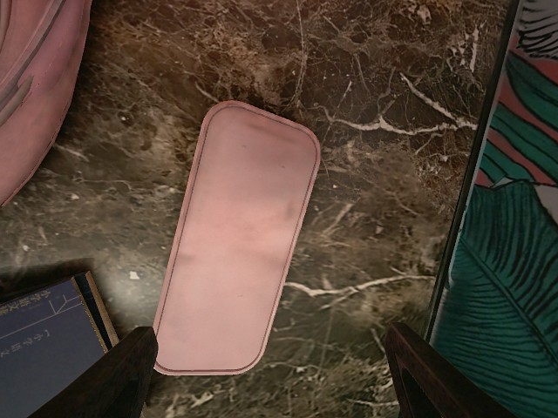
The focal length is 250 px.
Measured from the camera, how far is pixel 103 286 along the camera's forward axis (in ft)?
0.59

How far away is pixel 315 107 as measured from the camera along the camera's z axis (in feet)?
0.68

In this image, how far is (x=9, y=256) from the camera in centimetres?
16.0

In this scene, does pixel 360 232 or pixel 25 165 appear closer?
pixel 25 165

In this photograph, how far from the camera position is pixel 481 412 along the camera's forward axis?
0.187 ft

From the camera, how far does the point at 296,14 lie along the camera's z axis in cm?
18.8

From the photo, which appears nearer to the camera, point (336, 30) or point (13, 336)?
point (13, 336)

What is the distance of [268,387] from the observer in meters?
0.24

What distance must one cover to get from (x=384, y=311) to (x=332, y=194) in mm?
152

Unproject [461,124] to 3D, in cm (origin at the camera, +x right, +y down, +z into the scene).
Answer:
(19.3, -9.0, 26.1)

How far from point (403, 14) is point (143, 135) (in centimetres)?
24.1

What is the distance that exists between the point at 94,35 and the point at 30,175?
0.10m

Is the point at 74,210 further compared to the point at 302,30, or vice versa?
the point at 302,30

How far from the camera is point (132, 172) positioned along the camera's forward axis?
0.17 metres

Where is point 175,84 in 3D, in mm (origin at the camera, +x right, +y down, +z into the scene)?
(-72, -87, 171)

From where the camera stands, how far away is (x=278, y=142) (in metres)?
0.17

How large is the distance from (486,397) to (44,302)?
0.22 meters
